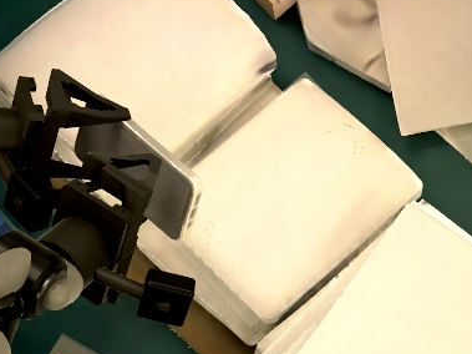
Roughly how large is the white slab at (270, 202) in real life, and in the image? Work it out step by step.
Physical span ≈ 23.5 cm
Edge pixels: (196, 267), (359, 127)
Span in the image = √((359 − 196)² + (267 − 127)²) = 215 px
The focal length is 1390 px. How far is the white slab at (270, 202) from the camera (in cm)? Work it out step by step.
Depth = focal length × physical span / span in the image = 1390 × 23.5 / 215 = 151.9 cm
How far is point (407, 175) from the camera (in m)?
1.51
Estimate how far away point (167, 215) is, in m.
1.29
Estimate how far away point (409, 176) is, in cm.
150.9
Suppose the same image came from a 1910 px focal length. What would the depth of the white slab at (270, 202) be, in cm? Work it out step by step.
Depth = focal length × physical span / span in the image = 1910 × 23.5 / 215 = 208.8 cm
